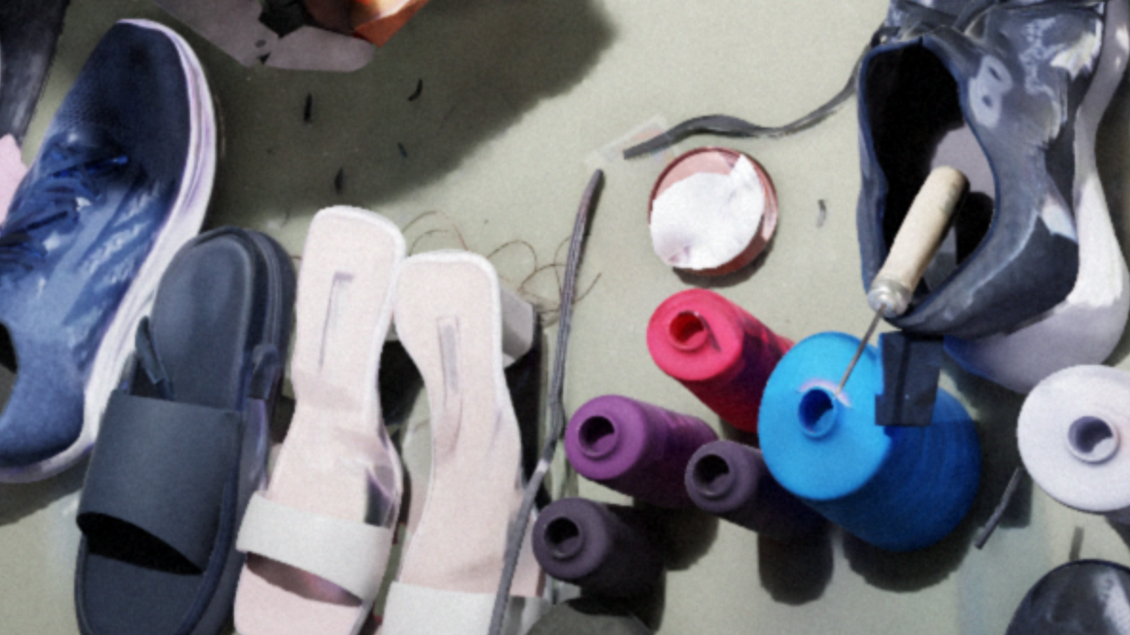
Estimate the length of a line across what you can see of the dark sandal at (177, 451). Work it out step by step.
Real size ≈ 9.0 cm
Opposite edges: (99, 431), (266, 474)
Apparent size = √((266 - 99)² + (474 - 431)²) = 172 px
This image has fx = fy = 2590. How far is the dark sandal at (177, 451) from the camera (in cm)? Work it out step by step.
Distance = focal length × real size / apparent size = 2590 × 9.0 / 172 = 135.5 cm
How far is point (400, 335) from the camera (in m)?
1.251
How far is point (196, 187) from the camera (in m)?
1.398
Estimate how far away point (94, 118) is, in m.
1.421
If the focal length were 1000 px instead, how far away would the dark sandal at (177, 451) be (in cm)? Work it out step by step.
Distance = focal length × real size / apparent size = 1000 × 9.0 / 172 = 52.3 cm
